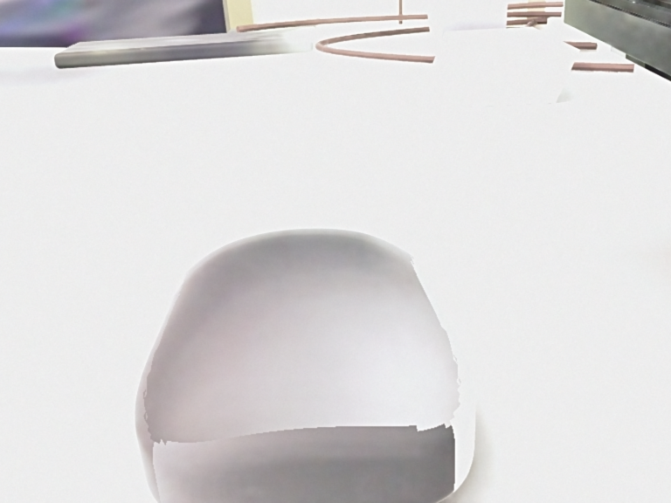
Between the cable located at <334, 40> and pixel <368, 367>, the one that comes first in depth is pixel <368, 367>.
From the camera, pixel <238, 265> is more distant than pixel <246, 395> by 1.0 inches.
The z-distance from the camera to pixel <439, 68> is 17.0 inches.
The cable located at <334, 40> lies at a distance from pixel <238, 265> of about 19.0 inches.
